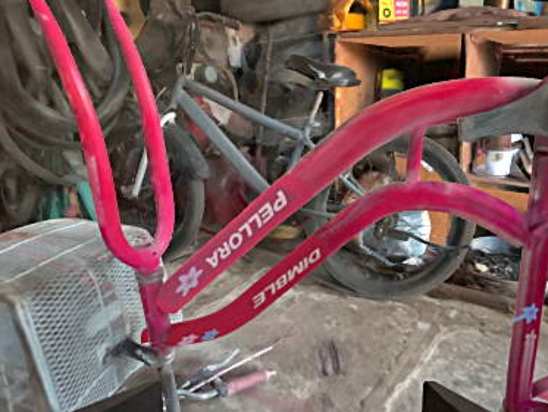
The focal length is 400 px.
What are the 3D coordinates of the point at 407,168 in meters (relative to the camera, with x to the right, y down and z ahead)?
(0.139, -0.039, 0.395)

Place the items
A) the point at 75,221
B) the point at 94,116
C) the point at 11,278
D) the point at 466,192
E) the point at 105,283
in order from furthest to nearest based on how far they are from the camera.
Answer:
the point at 75,221
the point at 105,283
the point at 11,278
the point at 94,116
the point at 466,192

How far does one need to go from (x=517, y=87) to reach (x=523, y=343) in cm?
26.2

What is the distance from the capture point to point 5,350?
525 mm

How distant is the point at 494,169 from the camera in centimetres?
109.7

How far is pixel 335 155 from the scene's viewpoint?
1.346 feet

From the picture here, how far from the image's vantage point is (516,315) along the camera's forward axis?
15.55 inches

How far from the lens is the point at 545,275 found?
0.369 m

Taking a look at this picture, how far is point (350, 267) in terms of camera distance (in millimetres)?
1167

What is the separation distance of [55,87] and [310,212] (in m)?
0.836

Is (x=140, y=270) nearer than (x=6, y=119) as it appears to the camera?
Yes

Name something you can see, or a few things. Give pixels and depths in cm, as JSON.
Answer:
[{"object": "grey bicycle", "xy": [184, 152], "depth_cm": 123.0}]

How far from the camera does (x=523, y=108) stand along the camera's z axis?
0.317 m

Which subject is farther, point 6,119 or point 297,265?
point 6,119

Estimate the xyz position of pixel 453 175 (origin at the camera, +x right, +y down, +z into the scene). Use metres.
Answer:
(0.481, -0.081, 1.009)

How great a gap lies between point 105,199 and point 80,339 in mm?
198

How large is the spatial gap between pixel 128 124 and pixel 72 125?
151 mm

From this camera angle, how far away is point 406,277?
1.117 metres
